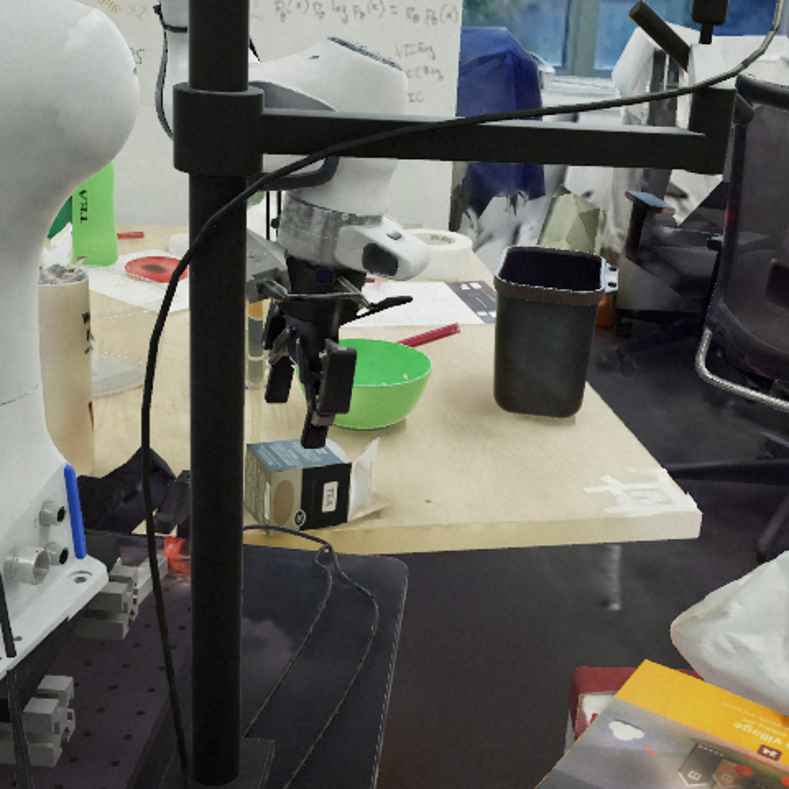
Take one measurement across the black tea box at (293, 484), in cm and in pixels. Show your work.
Real size: about 12.5 cm
Edge pixels: (244, 485), (374, 483)
Apparent size = sqrt((374 - 244)^2 + (485 - 483)^2) = 130 px
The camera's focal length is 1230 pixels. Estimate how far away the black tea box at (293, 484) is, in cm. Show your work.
Distance = focal length * real size / apparent size = 1230 * 12.5 / 130 = 118.3 cm
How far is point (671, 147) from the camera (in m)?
0.668
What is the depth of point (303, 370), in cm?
107.6
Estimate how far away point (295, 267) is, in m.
1.051
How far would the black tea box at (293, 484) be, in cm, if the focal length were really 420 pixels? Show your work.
Distance = focal length * real size / apparent size = 420 * 12.5 / 130 = 40.4 cm
